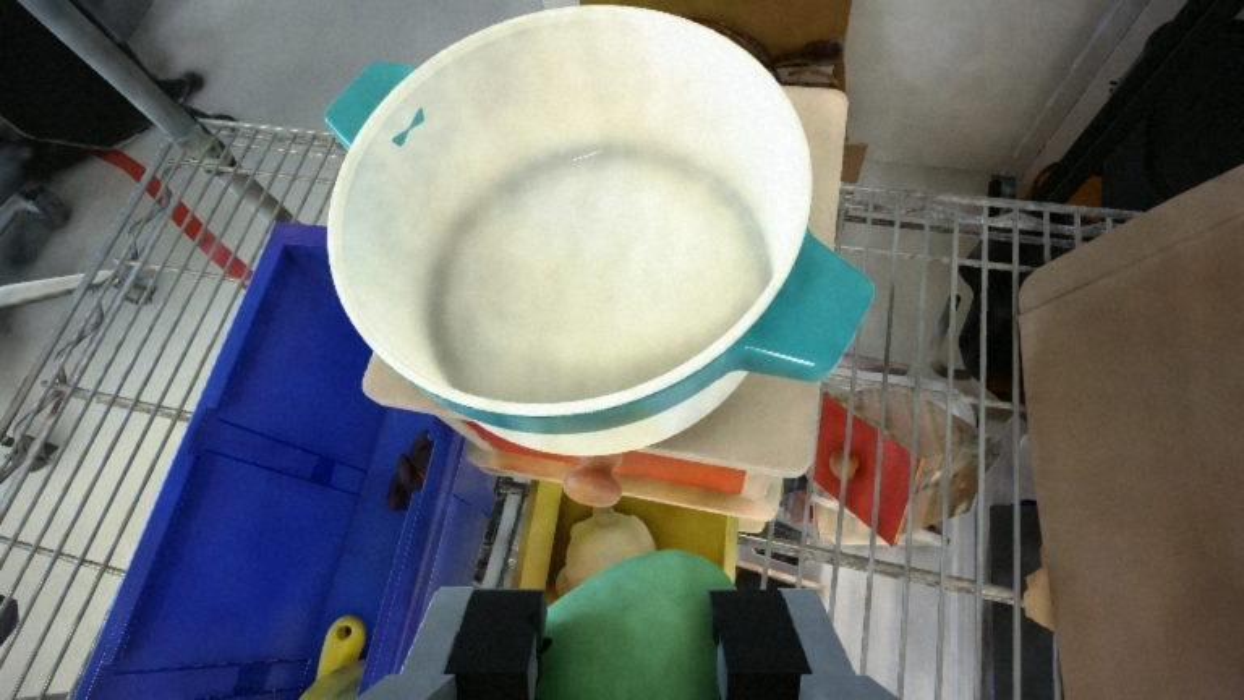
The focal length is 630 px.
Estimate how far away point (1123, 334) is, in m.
0.349
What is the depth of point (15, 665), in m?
1.143
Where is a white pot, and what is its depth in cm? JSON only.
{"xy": [590, 140], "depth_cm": 23.2}
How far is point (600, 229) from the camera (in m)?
0.224
